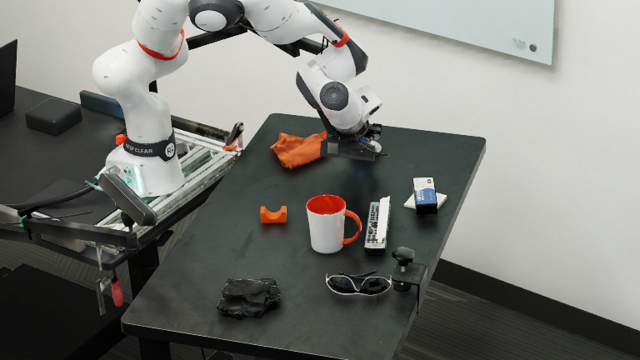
Query: How much greater is the camera distance to the spot at x=602, y=332 than to the orange cloth near x=307, y=148? (Unit: m)
Result: 0.60
Query: From this vantage point, how far off is the black clamp near x=404, y=281? (Unit: m)
Result: 2.99
Query: Camera distance of the long white strip near x=382, y=222? (Unit: m)
Result: 3.22
Query: How far do you reckon the glasses near x=382, y=283 is from the long white strip near x=382, y=222? (Unit: m)
Result: 0.25
Query: Along the viewing direction, how far away is the glasses near x=382, y=283? (Unit: m)
Result: 3.01
Query: Calculate the distance from the spot at x=585, y=250 to the spot at x=602, y=332. (Unit: m)
Result: 0.28
Query: How far does the whiteboard eraser box near x=427, y=186 lie from the point of view of this shot? (Unit: m)
Result: 3.34
